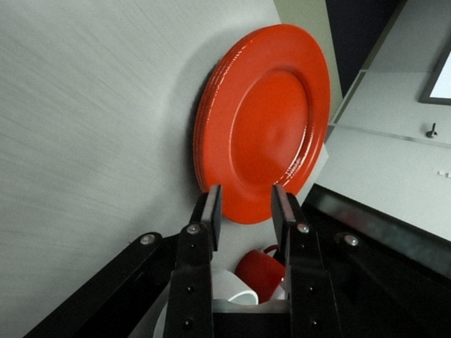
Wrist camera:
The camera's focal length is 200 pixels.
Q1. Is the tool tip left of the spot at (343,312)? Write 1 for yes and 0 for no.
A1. 1

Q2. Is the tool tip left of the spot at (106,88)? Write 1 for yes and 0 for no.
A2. 0

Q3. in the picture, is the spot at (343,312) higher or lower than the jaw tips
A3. The spot at (343,312) is lower in the picture.

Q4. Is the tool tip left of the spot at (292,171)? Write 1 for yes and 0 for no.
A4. 1

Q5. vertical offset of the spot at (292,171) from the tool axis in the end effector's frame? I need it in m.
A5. Go 0.079 m down.

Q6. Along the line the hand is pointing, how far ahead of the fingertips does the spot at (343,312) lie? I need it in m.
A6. Around 0.117 m to go.

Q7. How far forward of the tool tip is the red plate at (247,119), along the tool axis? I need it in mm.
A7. Approximately 118 mm.

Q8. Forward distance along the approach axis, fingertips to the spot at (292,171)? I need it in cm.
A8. Roughly 18.4 cm ahead of the tips.

